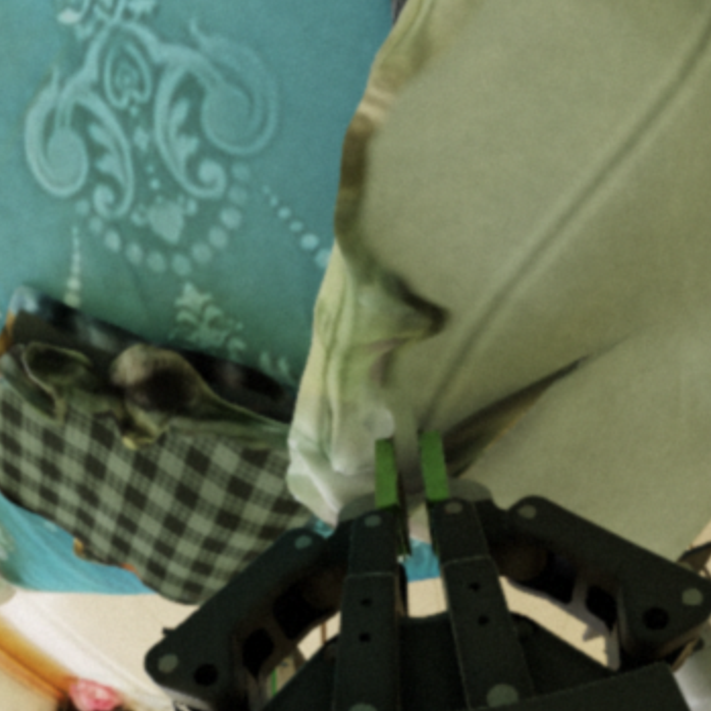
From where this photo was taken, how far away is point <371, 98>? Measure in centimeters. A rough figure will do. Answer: 14
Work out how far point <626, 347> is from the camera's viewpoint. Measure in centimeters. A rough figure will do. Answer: 16
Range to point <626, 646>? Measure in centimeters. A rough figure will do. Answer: 7
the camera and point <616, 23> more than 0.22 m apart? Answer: no
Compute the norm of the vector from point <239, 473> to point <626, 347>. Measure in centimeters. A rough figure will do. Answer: 30
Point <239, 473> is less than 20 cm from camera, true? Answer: no
